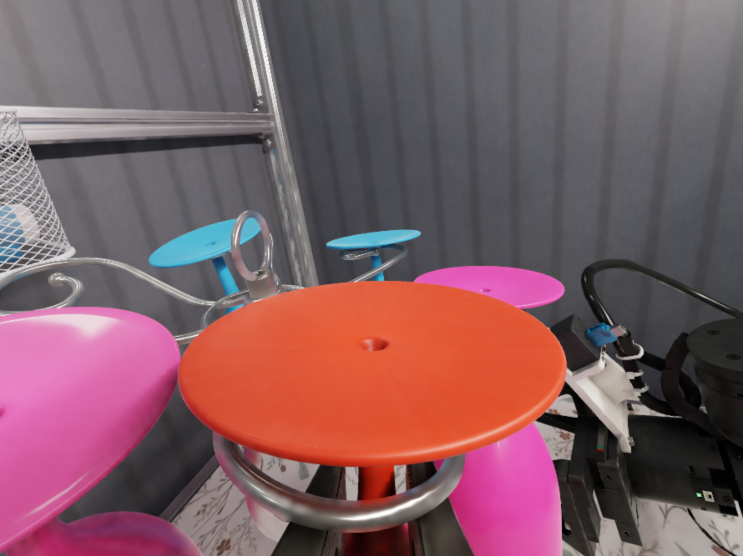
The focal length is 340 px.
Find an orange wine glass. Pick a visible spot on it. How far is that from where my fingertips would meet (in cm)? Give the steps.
Where the fingertips would meet: at (376, 456), depth ≈ 8.9 cm
Orange wine glass: at (277, 392), depth ≈ 5.3 cm
Forward = object depth − fingertip depth = 5.3 − 8.9 = -3.6 cm
Right of the fingertips ≈ -1.5 cm
Down from the fingertips ≈ -3.3 cm
Total distance = √(forward² + right² + down²) = √((-3.6)² + (-1.5)² + (-3.3)²) = 5.1 cm
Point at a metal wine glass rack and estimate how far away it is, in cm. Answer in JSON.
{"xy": [395, 508], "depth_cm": 5.6}
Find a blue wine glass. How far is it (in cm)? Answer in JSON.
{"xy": [191, 246], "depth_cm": 24.1}
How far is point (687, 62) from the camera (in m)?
0.390
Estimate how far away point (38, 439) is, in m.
0.069
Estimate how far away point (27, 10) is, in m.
0.313
